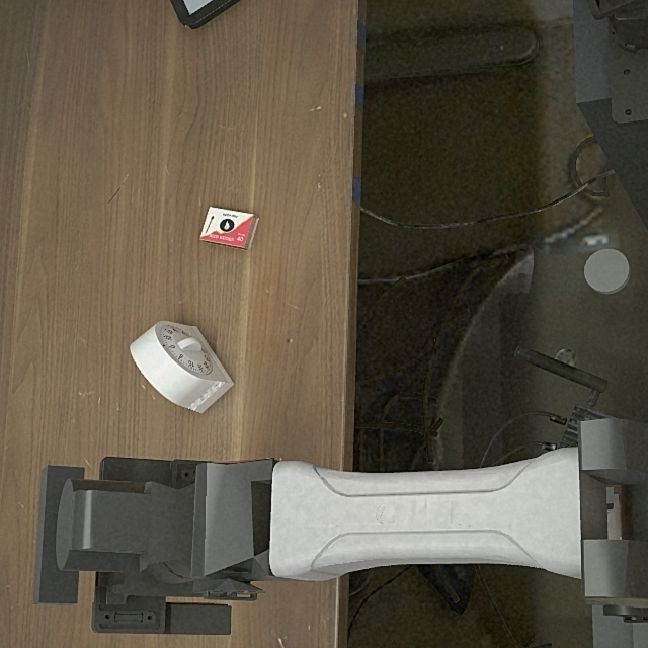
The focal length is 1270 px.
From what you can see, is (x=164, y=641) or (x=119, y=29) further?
(x=119, y=29)

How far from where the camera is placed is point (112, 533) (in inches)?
30.06

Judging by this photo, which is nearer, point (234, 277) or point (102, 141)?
point (234, 277)

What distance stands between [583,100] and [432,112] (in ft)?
3.483

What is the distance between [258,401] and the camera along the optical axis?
1245 millimetres

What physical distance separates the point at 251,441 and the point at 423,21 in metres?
1.170

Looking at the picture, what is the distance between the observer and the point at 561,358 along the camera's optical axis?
170.2 centimetres

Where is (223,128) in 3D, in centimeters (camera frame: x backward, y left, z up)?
(-134.2, 10.6, 20.7)

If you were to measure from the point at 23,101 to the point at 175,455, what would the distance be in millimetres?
476

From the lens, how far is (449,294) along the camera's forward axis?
2105mm

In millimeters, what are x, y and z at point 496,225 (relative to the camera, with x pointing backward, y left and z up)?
(-2134, -290, 166)

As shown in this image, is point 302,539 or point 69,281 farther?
point 69,281

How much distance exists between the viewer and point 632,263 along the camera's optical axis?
2.024 meters

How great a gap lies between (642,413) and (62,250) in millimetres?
988

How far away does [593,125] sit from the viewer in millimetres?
1236

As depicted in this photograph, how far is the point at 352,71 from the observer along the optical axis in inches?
50.97

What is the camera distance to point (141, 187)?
136.6 cm

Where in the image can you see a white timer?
(205, 382)
